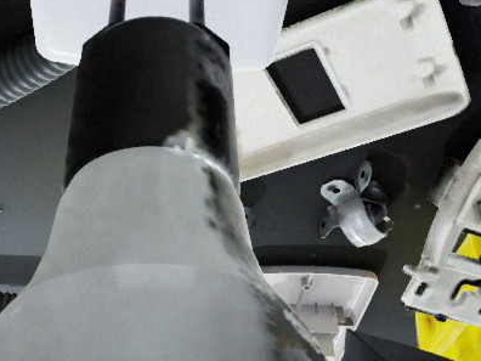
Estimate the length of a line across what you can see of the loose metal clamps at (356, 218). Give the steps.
True span: about 3.8 cm
Endpoints: (320, 188), (380, 238)
Span in the image = sqrt((380 - 320)^2 + (238 - 188)^2) = 78 px
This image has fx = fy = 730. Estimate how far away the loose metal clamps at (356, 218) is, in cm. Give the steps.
Depth = focal length * true span / span in the image = 730 * 3.8 / 78 = 35.6 cm
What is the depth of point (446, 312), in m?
0.336
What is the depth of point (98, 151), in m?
0.129
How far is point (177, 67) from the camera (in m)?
0.139
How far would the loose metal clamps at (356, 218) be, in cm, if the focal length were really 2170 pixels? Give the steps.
Depth = focal length * true span / span in the image = 2170 * 3.8 / 78 = 105.7 cm
